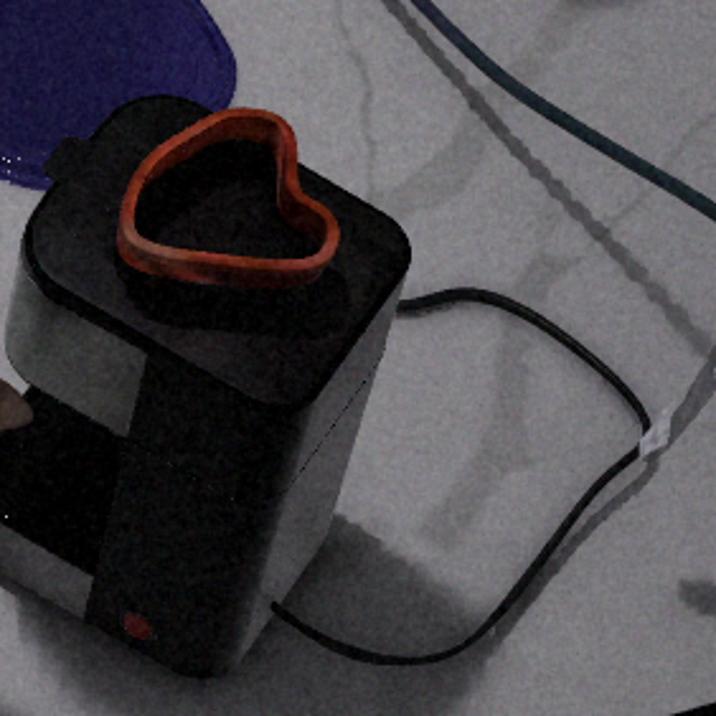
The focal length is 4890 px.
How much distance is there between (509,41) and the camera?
279.8cm

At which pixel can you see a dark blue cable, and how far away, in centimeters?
(585, 133), 263.7 centimeters

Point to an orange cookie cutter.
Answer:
(311,227)

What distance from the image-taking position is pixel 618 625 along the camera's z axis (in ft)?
8.477

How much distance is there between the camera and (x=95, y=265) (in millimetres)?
2339

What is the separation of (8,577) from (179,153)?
0.973ft

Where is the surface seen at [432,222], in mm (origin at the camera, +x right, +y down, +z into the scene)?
(42, -75, 2714)

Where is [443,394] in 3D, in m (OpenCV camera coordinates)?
(0.046, 0.020, 2.649)

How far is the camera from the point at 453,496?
8.569 ft

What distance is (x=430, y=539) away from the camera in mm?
2594

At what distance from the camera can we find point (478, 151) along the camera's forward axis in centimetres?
274.9

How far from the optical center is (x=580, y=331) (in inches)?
105.88

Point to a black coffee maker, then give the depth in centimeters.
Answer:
(214, 503), 239.0 centimeters

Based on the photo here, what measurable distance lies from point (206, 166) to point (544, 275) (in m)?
0.371

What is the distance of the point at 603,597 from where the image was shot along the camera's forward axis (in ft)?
8.504
